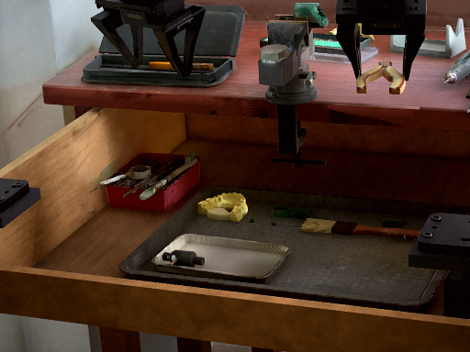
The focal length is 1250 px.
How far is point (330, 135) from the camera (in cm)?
187.0
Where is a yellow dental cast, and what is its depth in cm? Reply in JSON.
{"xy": [235, 204], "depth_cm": 164.5}
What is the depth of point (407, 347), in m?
1.275
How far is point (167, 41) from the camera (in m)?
1.402
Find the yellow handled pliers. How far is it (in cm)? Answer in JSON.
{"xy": [362, 83], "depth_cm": 145.3}
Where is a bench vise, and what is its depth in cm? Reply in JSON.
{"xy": [293, 87], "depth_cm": 155.1}
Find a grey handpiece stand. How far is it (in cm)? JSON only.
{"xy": [440, 49], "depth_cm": 173.2}
